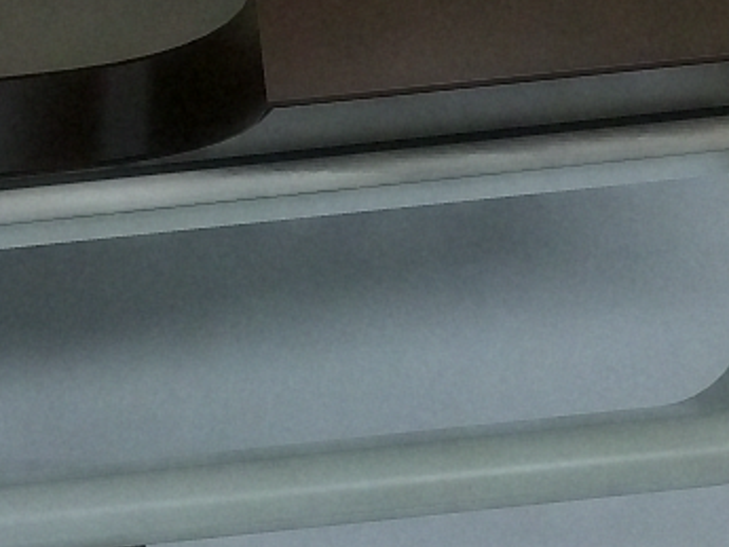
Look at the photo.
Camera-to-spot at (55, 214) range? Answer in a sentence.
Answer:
From where the picture was taken, the spot at (55, 214) is about 10.2 centimetres away.
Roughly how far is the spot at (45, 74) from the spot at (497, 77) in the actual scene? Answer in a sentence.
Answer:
Taking depth into account, the spot at (45, 74) and the spot at (497, 77) are 4.0 centimetres apart.
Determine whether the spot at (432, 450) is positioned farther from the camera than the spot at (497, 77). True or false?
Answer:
true
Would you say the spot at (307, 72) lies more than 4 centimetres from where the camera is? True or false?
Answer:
true
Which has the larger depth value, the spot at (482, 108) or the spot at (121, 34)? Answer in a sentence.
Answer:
Of the spot at (482, 108) and the spot at (121, 34), the one with the larger depth is the spot at (121, 34).
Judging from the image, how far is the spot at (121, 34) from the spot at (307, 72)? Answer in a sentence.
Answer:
The distance from the spot at (121, 34) to the spot at (307, 72) is 7.9 centimetres.
